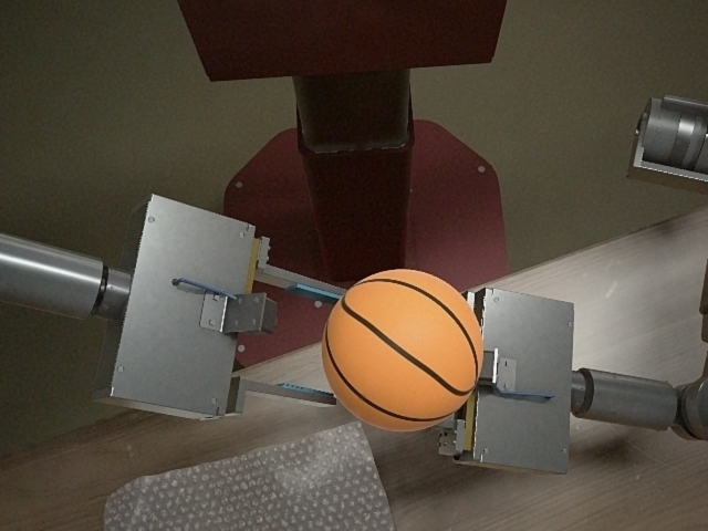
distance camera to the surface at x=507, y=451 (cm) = 65
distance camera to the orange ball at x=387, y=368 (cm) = 56
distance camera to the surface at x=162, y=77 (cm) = 197
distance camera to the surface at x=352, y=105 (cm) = 87
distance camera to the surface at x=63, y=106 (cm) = 196
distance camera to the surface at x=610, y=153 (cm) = 187
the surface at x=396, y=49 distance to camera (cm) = 72
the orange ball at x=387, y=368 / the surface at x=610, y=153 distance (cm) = 146
